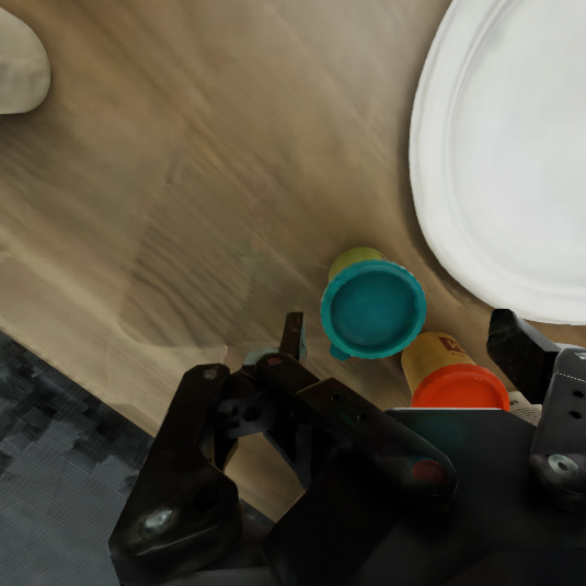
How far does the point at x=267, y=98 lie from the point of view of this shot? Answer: 0.197 m
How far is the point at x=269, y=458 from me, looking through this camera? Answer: 0.284 m
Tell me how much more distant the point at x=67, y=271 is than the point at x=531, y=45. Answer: 0.058 m
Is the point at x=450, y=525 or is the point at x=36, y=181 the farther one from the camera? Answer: The point at x=36, y=181
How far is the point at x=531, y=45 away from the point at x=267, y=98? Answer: 0.135 m
